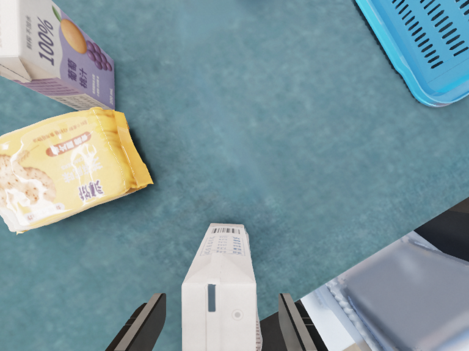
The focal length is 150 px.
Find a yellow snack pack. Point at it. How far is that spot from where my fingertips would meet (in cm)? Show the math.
Where the fingertips would meet: at (222, 301), depth ≈ 10.8 cm
Yellow snack pack: at (54, 165), depth ≈ 14.0 cm
Forward = object depth − fingertip depth = 14.0 − 10.8 = 3.2 cm
Right of the fingertips ≈ -16.0 cm
Down from the fingertips ≈ -10.0 cm
Distance = √(forward² + right² + down²) = √(3.2² + (-16.0)² + (-10.0)²) = 19.1 cm
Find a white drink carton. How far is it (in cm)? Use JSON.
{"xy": [227, 259], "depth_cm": 9.9}
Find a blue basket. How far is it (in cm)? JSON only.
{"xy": [422, 76], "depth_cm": 18.7}
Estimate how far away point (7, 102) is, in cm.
18.8
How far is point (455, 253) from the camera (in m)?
0.343
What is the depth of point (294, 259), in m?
0.188
